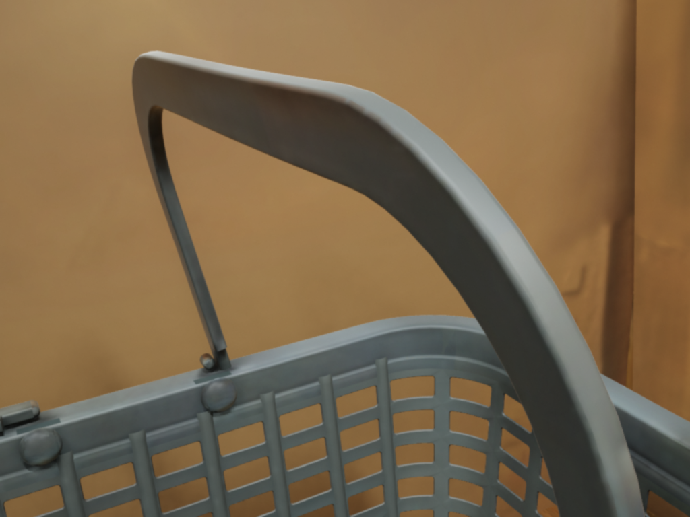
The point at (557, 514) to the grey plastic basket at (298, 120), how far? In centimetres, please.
I get 61.5 centimetres.
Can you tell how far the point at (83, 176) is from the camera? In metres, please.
Looks like 0.434 metres.
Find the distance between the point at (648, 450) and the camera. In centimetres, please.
It's about 34.1 centimetres away.
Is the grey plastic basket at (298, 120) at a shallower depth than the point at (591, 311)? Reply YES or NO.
YES
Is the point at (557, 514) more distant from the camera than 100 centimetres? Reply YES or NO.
NO
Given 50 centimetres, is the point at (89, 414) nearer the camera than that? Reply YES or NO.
YES
